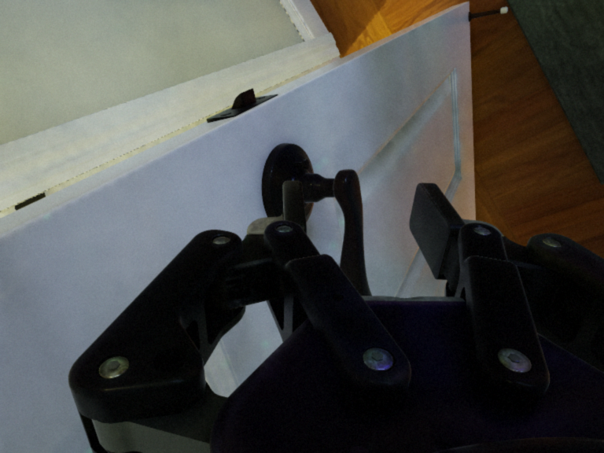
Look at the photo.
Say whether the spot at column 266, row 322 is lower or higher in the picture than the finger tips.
lower
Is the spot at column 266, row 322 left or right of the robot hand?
left
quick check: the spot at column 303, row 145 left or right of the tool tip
left
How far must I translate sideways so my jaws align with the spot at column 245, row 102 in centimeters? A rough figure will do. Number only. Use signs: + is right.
-6
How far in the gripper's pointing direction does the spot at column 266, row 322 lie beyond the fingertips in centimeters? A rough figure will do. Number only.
7
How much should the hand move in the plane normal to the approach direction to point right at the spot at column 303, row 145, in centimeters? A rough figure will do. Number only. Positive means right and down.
[-2, 3]
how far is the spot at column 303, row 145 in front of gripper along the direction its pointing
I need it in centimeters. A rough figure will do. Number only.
16
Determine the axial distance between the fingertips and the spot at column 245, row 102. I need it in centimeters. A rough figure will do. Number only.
13
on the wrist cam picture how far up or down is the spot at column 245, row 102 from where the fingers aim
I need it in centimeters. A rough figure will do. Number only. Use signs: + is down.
-1
